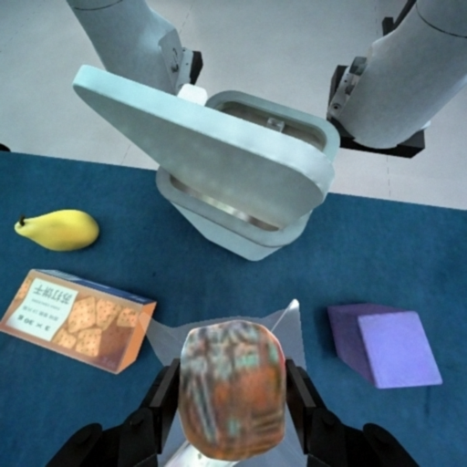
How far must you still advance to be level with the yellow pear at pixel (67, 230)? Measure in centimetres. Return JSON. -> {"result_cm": 13.2}
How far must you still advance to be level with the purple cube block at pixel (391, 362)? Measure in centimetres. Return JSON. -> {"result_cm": 6.0}
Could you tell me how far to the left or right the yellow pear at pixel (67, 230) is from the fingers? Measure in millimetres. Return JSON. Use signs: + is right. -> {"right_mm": -258}
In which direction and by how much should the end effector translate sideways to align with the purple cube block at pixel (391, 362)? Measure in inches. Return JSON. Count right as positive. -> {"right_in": 6.7}
